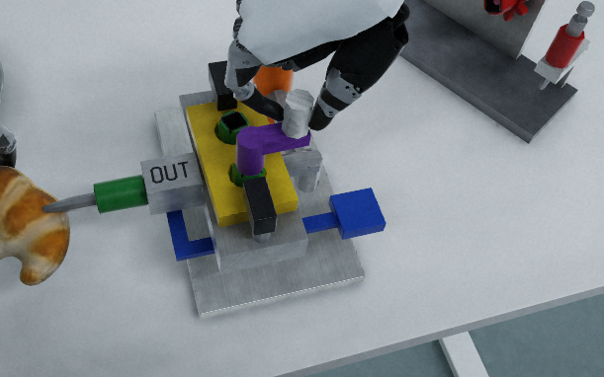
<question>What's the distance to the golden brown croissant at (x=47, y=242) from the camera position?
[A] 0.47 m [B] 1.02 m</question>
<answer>[A] 0.47 m</answer>
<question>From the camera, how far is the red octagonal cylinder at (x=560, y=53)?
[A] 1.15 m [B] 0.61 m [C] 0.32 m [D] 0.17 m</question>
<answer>[B] 0.61 m</answer>
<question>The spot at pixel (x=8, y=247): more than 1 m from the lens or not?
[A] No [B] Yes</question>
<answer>[A] No</answer>
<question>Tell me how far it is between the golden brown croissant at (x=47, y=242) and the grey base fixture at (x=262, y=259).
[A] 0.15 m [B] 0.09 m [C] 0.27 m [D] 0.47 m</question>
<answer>[A] 0.15 m</answer>
